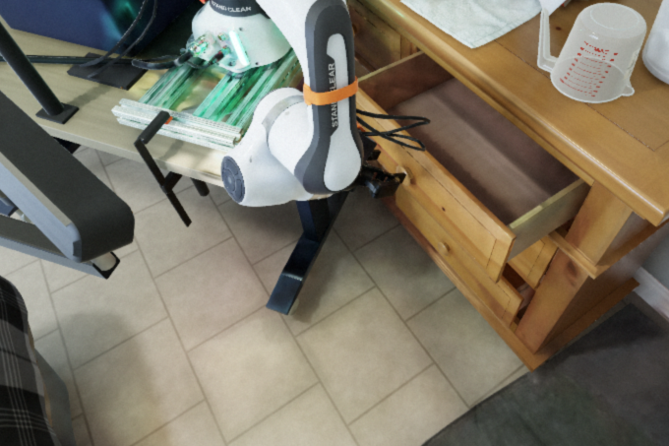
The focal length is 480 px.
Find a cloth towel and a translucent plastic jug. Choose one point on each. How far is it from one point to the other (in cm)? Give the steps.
Cloth towel: pixel (477, 15), depth ≈ 97.2 cm
Translucent plastic jug: pixel (598, 42), depth ≈ 73.8 cm
Offset in the image plane ≈ 19.2 cm
Depth offset = 97.2 - 73.8 = 23.4 cm
Straight-line distance = √(offset in the image plane² + depth offset²) = √(19.2² + 23.4²) = 30.3 cm
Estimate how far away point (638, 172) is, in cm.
71.8
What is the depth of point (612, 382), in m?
1.37
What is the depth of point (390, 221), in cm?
173.4
